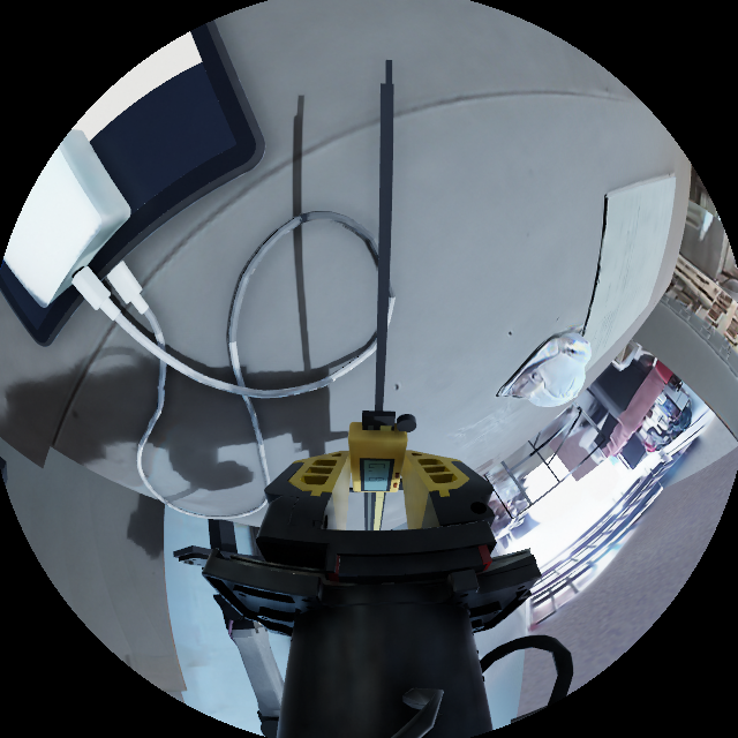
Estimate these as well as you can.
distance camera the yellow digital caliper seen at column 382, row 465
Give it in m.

0.139 metres

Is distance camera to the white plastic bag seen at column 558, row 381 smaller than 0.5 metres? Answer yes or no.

Yes

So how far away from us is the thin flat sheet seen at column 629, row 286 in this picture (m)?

0.259 metres

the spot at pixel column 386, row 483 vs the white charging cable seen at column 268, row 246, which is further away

The spot at pixel column 386, row 483

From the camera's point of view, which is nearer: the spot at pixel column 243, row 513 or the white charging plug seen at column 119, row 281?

The white charging plug seen at column 119, row 281

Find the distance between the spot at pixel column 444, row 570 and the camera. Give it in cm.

5.2 centimetres

